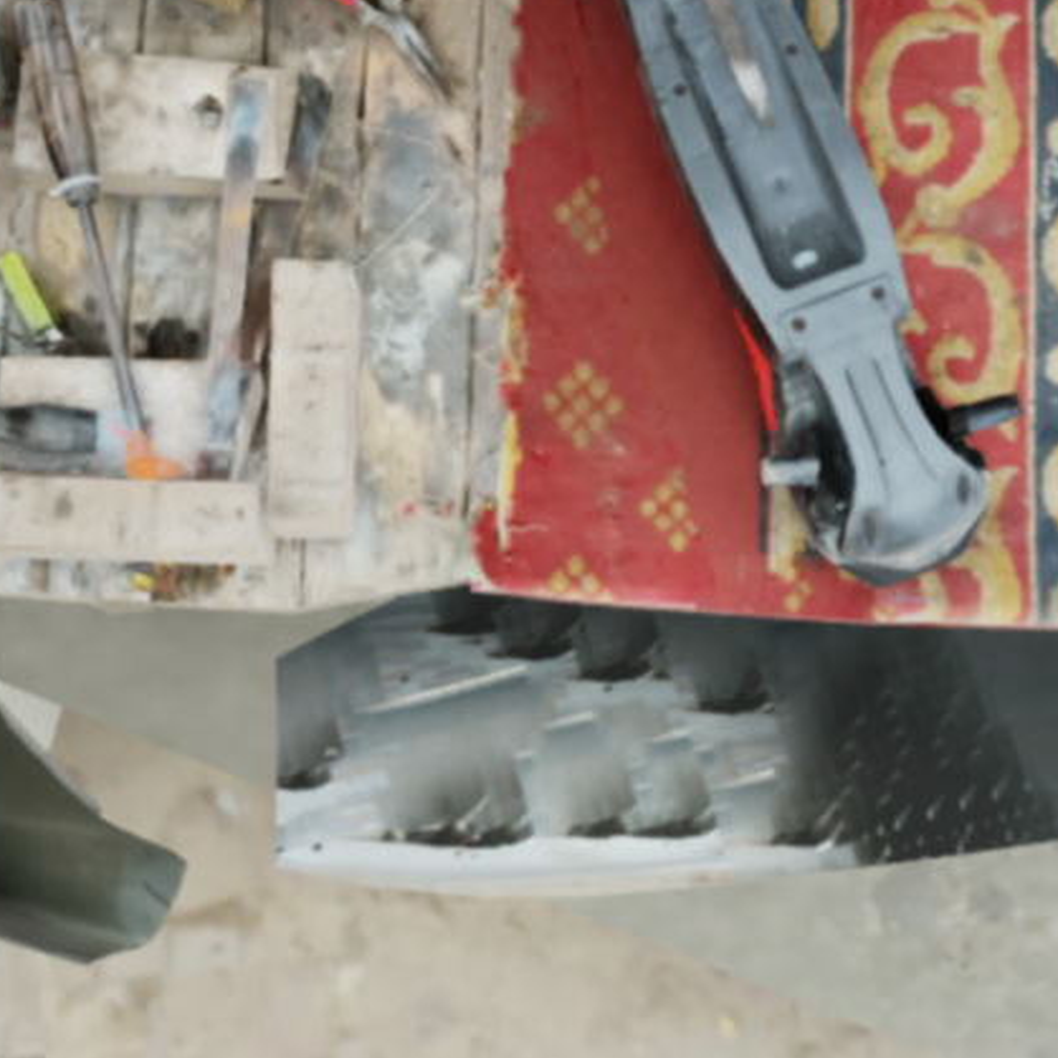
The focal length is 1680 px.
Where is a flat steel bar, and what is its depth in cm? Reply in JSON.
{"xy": [244, 145], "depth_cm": 129.8}
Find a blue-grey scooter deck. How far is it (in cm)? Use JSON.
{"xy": [806, 294], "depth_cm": 129.5}
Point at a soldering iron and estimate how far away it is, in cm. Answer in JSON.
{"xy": [54, 115], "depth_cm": 125.0}
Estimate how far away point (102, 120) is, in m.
1.291
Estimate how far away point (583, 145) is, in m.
1.396
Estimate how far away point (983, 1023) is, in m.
2.064
